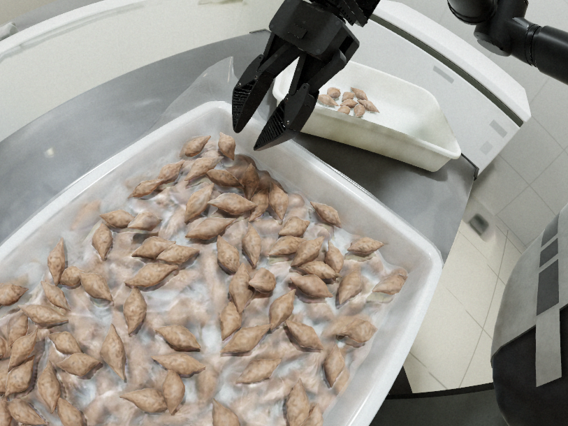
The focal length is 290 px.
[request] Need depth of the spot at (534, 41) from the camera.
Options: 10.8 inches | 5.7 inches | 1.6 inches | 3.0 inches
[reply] 10.8 inches
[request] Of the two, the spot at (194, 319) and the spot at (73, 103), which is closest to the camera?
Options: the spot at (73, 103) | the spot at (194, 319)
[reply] the spot at (194, 319)
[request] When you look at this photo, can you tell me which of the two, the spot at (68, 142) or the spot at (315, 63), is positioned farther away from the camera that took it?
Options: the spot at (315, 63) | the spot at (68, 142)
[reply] the spot at (68, 142)
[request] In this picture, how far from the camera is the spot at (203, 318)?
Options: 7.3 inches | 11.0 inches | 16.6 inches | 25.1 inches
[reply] 11.0 inches
